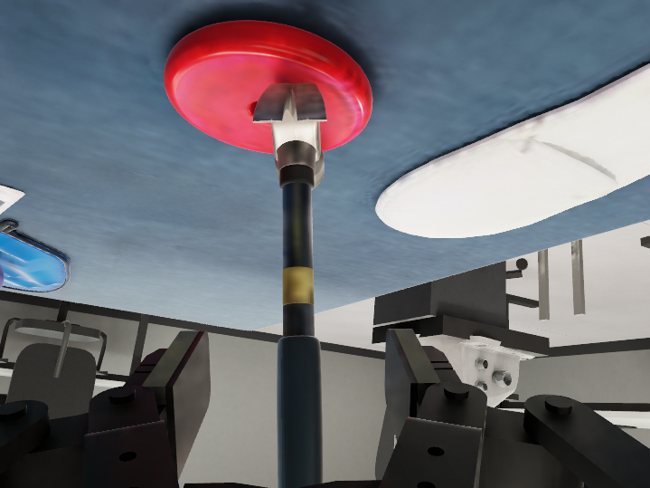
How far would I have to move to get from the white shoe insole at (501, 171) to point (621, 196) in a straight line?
~10.0 cm

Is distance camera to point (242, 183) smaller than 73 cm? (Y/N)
Y

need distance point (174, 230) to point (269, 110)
~32.8 cm

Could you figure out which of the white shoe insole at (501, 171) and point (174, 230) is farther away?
point (174, 230)

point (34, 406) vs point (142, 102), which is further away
point (142, 102)

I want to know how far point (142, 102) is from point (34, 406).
~22.1 cm

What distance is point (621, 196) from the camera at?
~35.0 cm

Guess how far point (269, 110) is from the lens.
~19.9 cm

